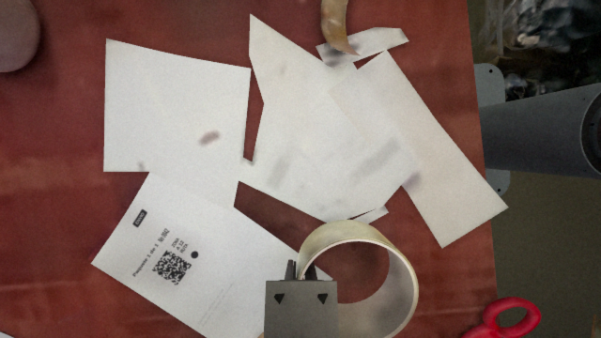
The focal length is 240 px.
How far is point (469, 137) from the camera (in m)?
0.23
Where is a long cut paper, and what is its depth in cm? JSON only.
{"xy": [435, 185], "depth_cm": 23.2}
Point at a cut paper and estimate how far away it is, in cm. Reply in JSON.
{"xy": [301, 136], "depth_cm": 22.8}
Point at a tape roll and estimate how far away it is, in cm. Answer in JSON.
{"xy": [388, 315], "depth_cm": 18.8}
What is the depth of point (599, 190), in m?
1.24
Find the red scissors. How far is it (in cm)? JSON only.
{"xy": [535, 317], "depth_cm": 23.5}
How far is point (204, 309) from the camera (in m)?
0.24
